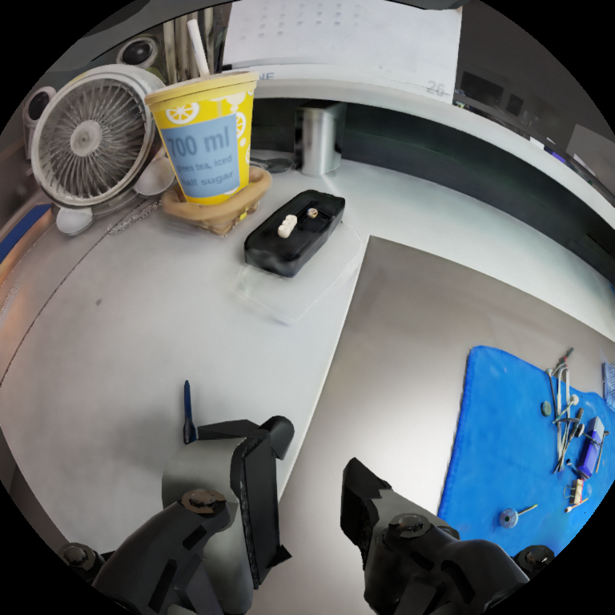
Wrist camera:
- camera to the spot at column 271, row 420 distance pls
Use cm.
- Roughly 6.9 centimetres.
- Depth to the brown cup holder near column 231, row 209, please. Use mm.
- Close to 192 millimetres.
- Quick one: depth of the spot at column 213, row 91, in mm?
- Close to 112 millimetres.
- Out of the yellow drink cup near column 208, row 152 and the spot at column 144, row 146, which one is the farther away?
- The spot at column 144, row 146 is further.
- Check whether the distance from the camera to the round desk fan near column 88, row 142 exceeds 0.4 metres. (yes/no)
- No
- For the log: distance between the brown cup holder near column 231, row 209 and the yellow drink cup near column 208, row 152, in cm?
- I'd say 5.5 centimetres.
